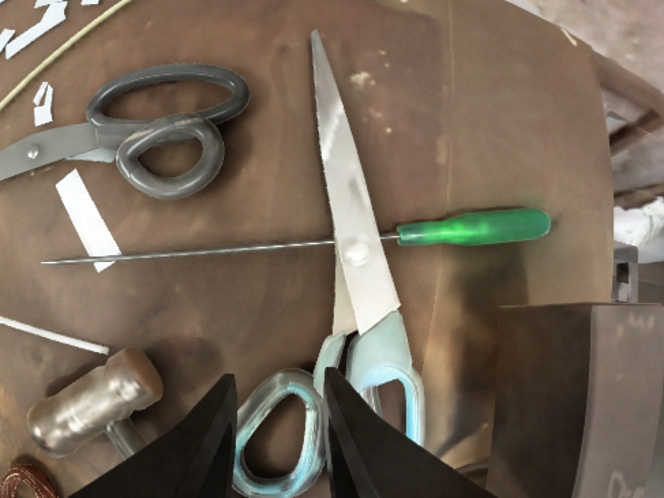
**Which way should you move, and how far in each direction, so you point directly at the white paper strip @ [92, 228]?
A) 100 mm right, 18 mm up B) 100 mm left, 18 mm up**
B

**What lateral offset do the fingertips have to make up to be aligned with the green-handled screwdriver @ [473, 227]?
A) 93 mm right B) 93 mm left**
A

**The hammer @ [56, 422]: nearer than 250 mm to the end effector's fingertips?
A) No B) Yes**
B

